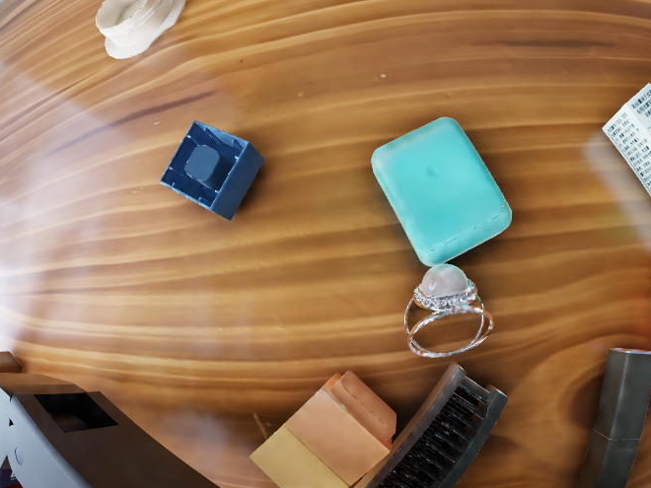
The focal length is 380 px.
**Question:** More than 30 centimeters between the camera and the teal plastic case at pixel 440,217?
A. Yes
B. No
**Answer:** B. No

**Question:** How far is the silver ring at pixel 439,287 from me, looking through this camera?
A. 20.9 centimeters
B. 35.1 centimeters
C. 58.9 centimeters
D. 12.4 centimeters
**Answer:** D. 12.4 centimeters

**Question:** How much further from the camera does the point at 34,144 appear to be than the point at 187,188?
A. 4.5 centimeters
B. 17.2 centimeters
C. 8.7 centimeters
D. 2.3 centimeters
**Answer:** A. 4.5 centimeters

